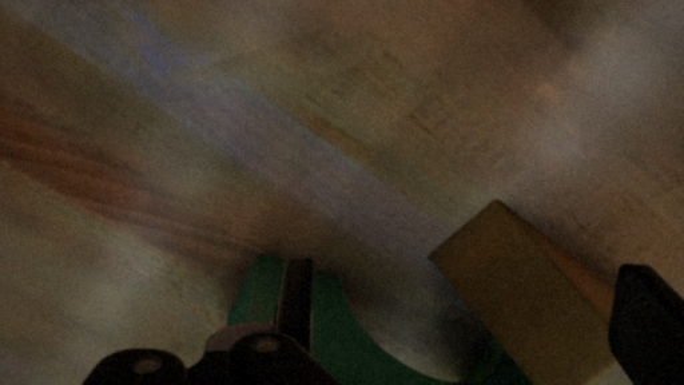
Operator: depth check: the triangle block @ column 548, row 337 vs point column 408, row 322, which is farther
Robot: point column 408, row 322
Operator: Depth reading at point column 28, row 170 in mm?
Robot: 252 mm
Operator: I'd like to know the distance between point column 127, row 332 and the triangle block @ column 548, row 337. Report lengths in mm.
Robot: 173 mm
